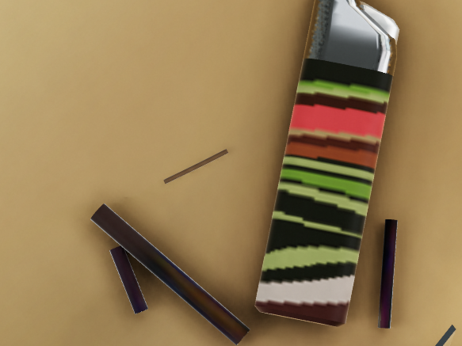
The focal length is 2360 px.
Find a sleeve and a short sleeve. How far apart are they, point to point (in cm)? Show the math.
Sleeve: at (128, 237), depth ≈ 59.0 cm
Short sleeve: at (119, 256), depth ≈ 59.1 cm
Offset in the image plane ≈ 0.5 cm
Depth offset = 59.1 - 59.0 = 0.1 cm
Straight-line distance = √(offset in the image plane² + depth offset²) = √(0.5² + 0.1²) = 0.5 cm
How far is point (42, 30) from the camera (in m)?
0.600
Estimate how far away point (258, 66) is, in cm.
59.9
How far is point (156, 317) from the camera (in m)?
0.594
